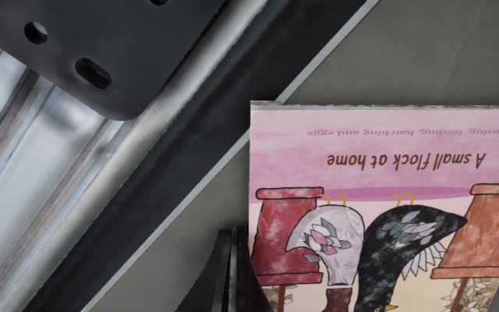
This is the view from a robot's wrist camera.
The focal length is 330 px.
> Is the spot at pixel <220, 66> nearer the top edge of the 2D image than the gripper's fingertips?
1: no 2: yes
2
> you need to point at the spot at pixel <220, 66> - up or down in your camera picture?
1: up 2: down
1
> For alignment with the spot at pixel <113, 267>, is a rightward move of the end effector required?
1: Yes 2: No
2
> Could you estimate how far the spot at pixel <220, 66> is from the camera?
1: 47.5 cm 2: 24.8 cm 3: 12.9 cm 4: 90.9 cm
3
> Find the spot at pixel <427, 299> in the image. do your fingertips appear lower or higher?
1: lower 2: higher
2
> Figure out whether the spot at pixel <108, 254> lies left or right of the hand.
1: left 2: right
1
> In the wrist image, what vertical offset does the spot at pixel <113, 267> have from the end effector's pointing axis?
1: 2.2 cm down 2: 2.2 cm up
1
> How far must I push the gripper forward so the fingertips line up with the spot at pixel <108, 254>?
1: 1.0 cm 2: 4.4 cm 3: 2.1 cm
1
